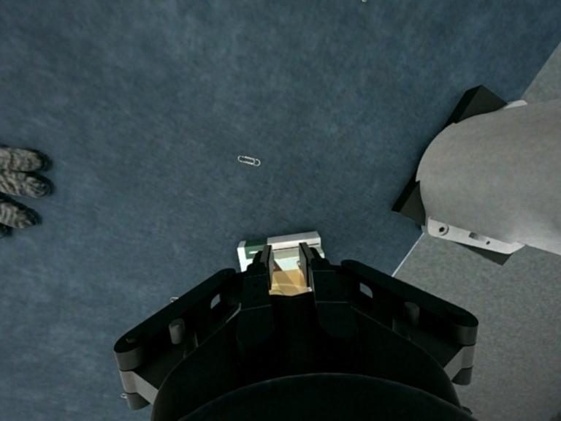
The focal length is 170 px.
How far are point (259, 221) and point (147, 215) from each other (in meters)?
0.150

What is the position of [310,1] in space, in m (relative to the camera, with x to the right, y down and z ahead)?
(0.032, -0.227, 0.183)

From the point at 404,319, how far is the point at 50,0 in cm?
39.5

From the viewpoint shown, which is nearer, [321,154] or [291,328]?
[291,328]

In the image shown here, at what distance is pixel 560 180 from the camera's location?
122 mm

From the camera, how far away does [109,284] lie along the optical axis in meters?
0.248

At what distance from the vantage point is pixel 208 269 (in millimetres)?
252

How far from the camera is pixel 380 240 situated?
257 millimetres

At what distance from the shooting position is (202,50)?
18.7cm

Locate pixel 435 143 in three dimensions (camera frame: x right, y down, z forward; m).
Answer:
(0.192, -0.083, 0.209)

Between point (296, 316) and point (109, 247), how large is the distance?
0.296 m

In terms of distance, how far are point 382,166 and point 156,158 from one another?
0.968 feet

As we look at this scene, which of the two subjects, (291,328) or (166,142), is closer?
(291,328)

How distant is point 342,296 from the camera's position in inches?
2.72

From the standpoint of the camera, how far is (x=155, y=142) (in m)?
0.207

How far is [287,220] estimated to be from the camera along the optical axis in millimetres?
241

